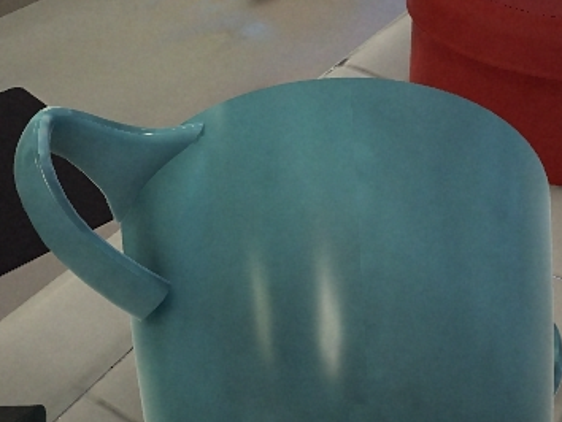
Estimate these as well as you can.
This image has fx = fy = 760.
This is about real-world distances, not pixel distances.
- Measure point <202, 326> to point <370, 135>, straight line. Reply in plain English.
- About 0.04 m, straight-line.
- Measure point <257, 127> to point <183, 418>, straight line. Reply in plain English.
- About 0.05 m, straight-line.
- Measure point <453, 346> to point <243, 400>, straight line. Reply in plain English.
- About 0.03 m, straight-line.
- From where this photo was taken, how far away is point <183, 418>? Reply in plain English.
- Depth: 0.12 m.
- How far is point <243, 400> from where the picture was taken? Reply in plain English.
- Estimated at 0.12 m.
